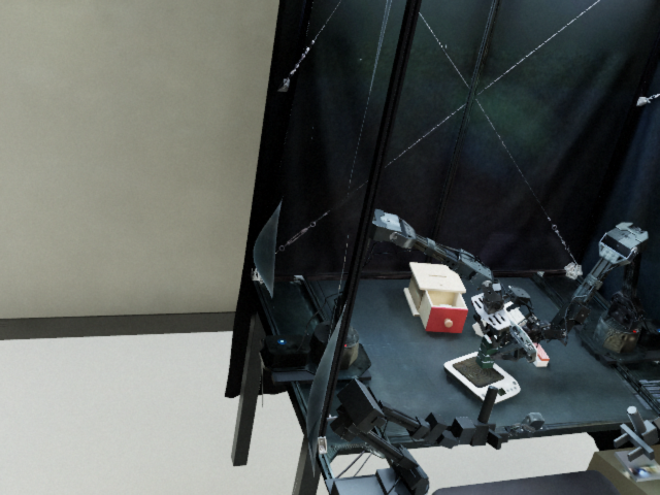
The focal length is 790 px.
What is the distance between the wooden toy coin box @ (435, 286) and the white toy cooker @ (479, 387), measured point to point?
A. 0.8m
B. 0.4m
B. 0.4m
Compute the depth of the wooden toy coin box @ (435, 286) in camera coordinates.
A. 2.4m
B. 1.4m
C. 0.8m
A. 2.4m
Could you work out the distance between the surface at (461, 163) and the surface at (617, 158)?
A. 1.2m
B. 2.5m
C. 0.6m
C. 0.6m
What's the depth of the white toy cooker @ (479, 387) in this frame?
A. 2.1m
B. 7.5m
C. 4.0m
A. 2.1m
Could you estimate how far the surface at (617, 158) is from the camera?
A. 5.0m
B. 1.4m
C. 2.7m
C. 2.7m
